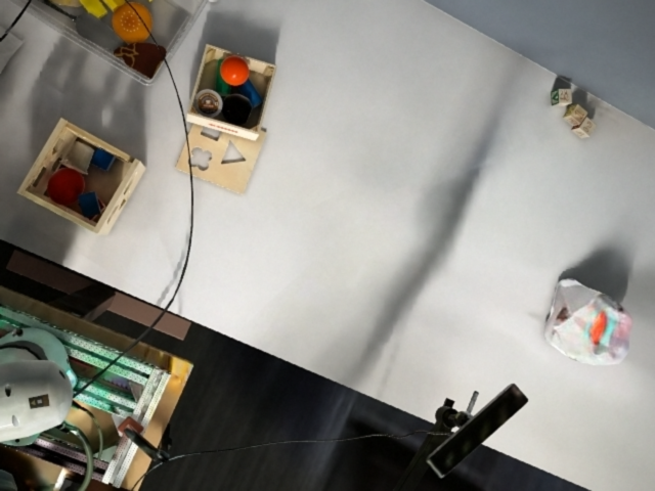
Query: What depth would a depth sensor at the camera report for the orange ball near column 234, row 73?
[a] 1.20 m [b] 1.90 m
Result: [a] 1.20 m
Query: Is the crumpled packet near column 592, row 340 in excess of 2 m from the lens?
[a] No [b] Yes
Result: [a] No
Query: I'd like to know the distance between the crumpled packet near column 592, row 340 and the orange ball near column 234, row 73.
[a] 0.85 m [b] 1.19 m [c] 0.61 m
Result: [a] 0.85 m
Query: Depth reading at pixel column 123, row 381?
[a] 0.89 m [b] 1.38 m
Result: [b] 1.38 m
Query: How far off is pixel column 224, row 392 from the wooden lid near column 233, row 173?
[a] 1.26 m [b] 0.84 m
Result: [a] 1.26 m
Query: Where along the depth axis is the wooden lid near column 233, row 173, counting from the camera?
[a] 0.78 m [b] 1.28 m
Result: [b] 1.28 m
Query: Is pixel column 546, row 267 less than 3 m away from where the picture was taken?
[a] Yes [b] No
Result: [a] Yes
